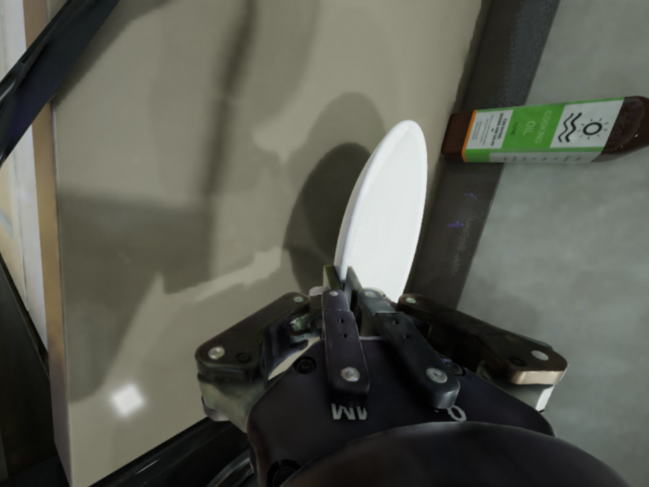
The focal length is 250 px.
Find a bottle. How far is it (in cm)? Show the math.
Position in the image: (548, 128)
Opposite edges: (548, 103), (553, 162)
Size in the image = √((553 - 548)² + (162 - 103)²) = 59 px
Actual size ≈ 9.2 cm
Distance from the camera = focal length × actual size / size in the image = 250 × 9.2 / 59 = 39.0 cm
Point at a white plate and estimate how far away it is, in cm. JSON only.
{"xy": [400, 188], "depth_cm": 25.4}
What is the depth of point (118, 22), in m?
0.090
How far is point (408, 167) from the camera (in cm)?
24.0
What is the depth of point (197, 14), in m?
0.109
